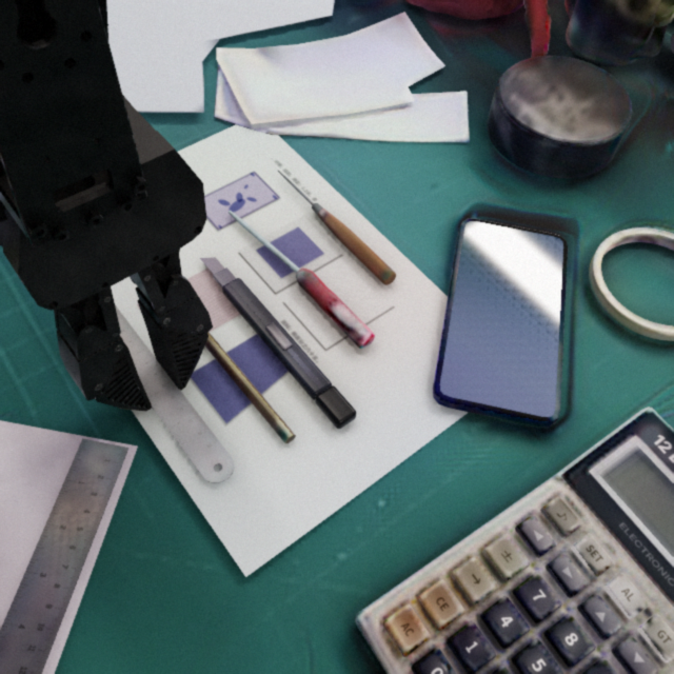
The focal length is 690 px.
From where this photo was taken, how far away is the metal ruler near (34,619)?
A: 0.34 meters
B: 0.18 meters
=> A
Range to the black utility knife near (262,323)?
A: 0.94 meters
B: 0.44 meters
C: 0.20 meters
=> B
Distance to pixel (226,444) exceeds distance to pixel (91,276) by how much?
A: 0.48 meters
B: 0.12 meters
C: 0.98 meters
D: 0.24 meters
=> B
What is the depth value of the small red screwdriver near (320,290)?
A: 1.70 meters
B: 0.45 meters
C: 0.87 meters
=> B
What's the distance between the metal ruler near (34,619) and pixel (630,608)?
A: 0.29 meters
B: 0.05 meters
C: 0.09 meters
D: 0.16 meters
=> A
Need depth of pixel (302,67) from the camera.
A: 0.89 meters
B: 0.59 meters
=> B
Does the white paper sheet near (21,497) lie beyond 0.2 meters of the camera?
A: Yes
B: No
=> A
